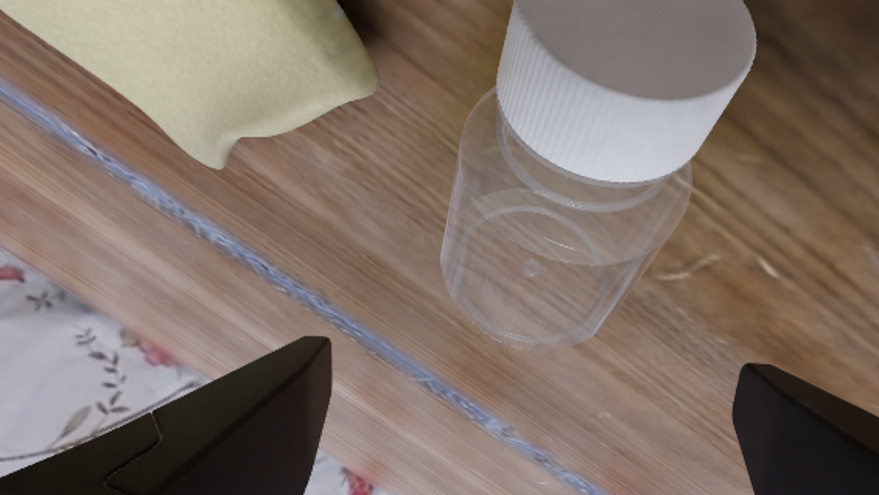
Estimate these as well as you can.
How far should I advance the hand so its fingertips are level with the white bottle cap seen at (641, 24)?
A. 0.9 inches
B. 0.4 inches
B
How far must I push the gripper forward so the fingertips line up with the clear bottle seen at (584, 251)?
0.6 inches
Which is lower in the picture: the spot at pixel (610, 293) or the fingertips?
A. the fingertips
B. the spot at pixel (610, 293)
A
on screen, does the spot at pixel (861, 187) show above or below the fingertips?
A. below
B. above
B
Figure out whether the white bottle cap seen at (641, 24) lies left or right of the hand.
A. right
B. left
A
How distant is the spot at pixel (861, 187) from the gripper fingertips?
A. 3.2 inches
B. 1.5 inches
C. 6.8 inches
A
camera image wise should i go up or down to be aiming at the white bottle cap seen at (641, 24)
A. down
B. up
B
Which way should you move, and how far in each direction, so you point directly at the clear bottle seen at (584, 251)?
Right by 0.4 inches, up by 0.6 inches
